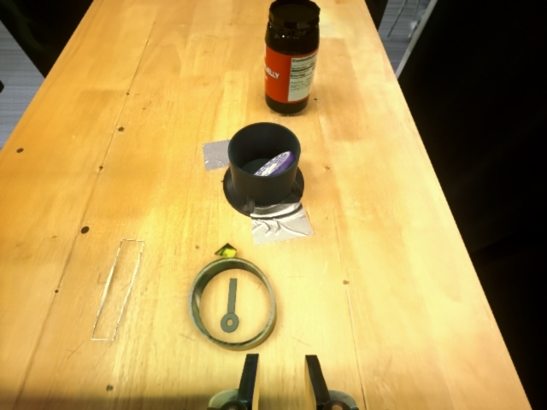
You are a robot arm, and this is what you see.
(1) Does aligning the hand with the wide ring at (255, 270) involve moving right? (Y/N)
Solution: N
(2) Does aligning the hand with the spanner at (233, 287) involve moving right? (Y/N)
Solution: N
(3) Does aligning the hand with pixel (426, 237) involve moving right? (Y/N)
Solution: Y
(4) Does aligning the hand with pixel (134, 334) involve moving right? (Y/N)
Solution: N
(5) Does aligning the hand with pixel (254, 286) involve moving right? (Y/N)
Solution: N
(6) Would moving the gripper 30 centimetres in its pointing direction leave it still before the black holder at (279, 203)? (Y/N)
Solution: N
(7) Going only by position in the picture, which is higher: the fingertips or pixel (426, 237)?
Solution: pixel (426, 237)
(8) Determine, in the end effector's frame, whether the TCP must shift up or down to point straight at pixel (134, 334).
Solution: down
